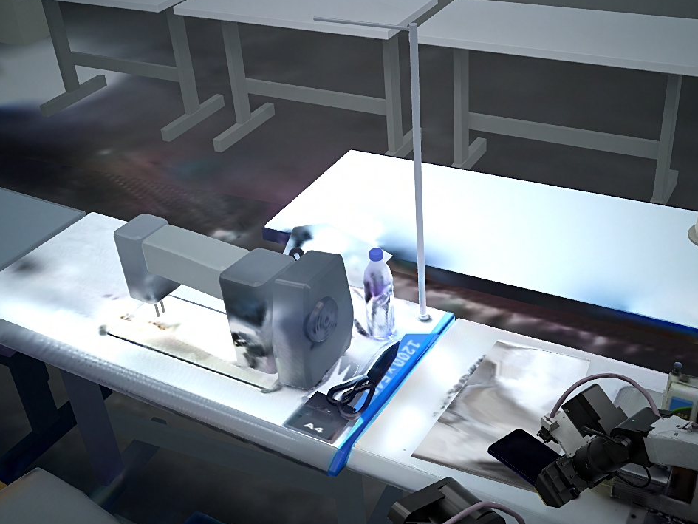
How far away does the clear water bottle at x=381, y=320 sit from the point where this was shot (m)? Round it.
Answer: Depth: 2.0 m.
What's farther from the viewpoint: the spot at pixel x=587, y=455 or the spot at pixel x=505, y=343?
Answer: The farther one is the spot at pixel x=505, y=343.
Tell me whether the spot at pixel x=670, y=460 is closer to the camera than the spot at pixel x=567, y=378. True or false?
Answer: True.
